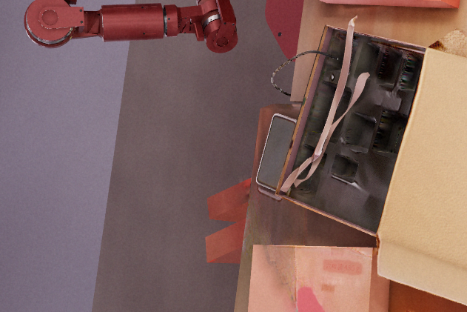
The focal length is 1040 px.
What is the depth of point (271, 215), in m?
2.185
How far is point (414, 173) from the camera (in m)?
1.862
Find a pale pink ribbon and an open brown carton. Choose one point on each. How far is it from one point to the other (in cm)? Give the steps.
Pale pink ribbon: pixel (348, 57), depth ≈ 199.0 cm
Open brown carton: pixel (436, 217), depth ≈ 184.7 cm
Offset in the image plane ≈ 33.0 cm
Depth offset = 199.0 - 184.7 = 14.3 cm
Total distance = sqrt(offset in the image plane^2 + depth offset^2) = sqrt(33.0^2 + 14.3^2) = 36.0 cm
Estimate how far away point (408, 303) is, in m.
1.930
